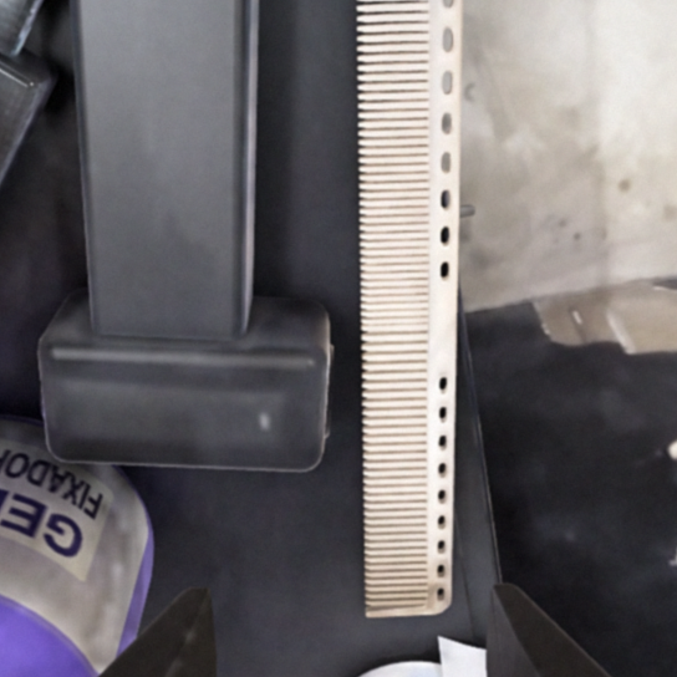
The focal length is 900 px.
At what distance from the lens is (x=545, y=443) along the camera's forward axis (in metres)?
0.873

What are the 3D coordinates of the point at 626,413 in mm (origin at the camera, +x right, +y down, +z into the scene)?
(288, 75, 892)

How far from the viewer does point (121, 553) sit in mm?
244

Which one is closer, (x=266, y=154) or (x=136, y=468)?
(x=266, y=154)

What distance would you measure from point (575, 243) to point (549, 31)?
253mm

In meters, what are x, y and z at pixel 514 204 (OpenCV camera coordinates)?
(0.210, -0.160, 1.071)

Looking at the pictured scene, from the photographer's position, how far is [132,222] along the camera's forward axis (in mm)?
208

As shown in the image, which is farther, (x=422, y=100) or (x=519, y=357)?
(x=519, y=357)

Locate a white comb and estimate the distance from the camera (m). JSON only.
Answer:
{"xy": [406, 533], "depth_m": 0.286}

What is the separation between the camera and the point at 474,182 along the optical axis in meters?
1.058

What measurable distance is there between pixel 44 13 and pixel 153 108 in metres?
0.046

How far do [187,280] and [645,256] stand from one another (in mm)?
985

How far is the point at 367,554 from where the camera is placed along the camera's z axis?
0.957ft

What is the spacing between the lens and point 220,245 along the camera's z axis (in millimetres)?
210

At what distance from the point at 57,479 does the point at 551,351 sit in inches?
33.13

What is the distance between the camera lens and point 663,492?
78.3cm

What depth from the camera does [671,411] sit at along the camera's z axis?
0.882 metres

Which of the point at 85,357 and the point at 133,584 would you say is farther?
the point at 133,584
